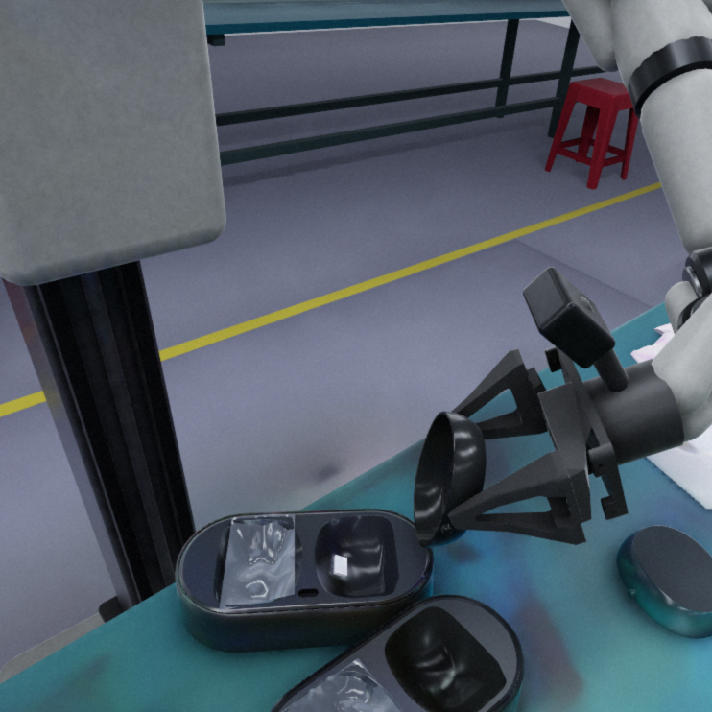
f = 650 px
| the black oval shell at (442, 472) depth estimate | 18 in. |
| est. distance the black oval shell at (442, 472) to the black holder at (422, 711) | 6 in. |
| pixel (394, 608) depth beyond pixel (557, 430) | 2 in. |
